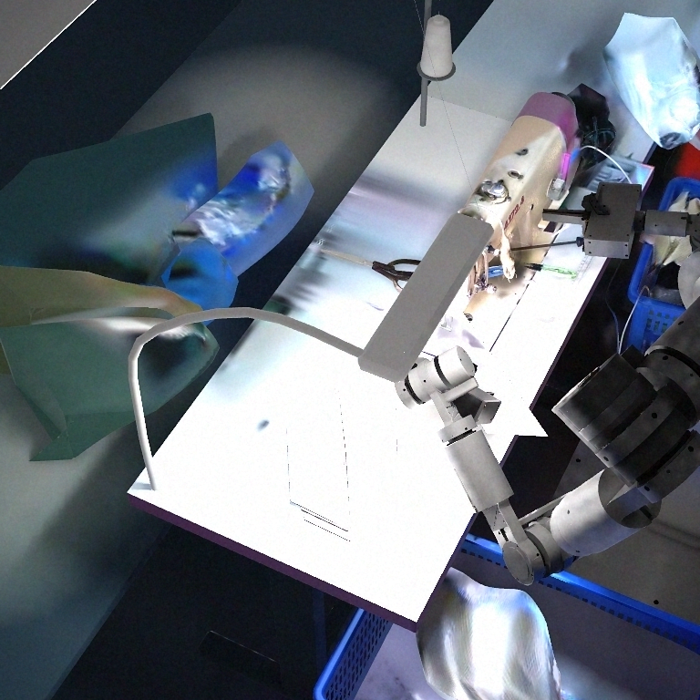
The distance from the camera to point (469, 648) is 2.3 metres.
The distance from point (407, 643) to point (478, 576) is 0.2 metres.
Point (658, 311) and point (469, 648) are 0.8 metres apart.
